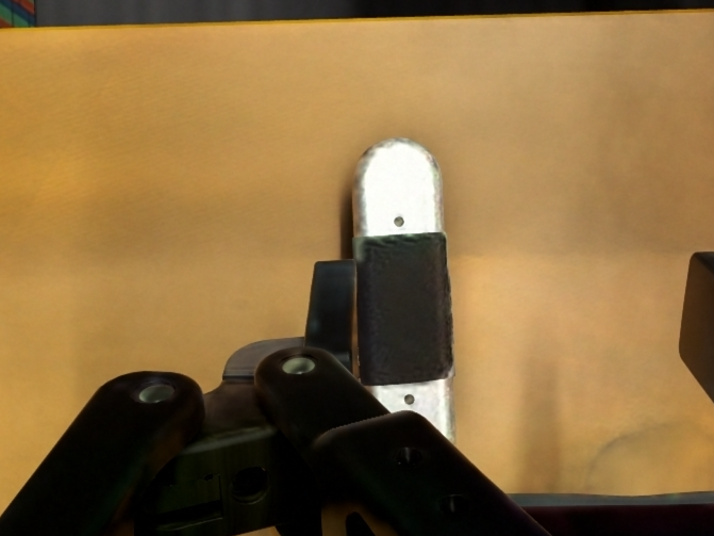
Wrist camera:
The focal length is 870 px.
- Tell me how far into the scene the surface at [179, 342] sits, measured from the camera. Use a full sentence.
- Seen from the camera, the surface at [179, 342] lies at a depth of 9.6 inches.
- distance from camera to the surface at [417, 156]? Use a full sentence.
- Relative to the camera, the surface at [417, 156] sits at a depth of 8.5 inches.
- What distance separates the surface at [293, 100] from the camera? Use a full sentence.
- The surface at [293, 100] has a depth from the camera of 9.5 inches.
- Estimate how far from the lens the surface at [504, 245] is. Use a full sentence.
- In this image, the depth of the surface at [504, 245] is roughly 9.5 inches.
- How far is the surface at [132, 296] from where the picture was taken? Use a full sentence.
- As far as I can tell, the surface at [132, 296] is 9.6 inches from the camera.
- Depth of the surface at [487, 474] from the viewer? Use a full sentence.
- Relative to the camera, the surface at [487, 474] sits at a depth of 9.5 inches.
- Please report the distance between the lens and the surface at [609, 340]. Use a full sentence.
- The surface at [609, 340] appears at a camera distance of 9.4 inches.
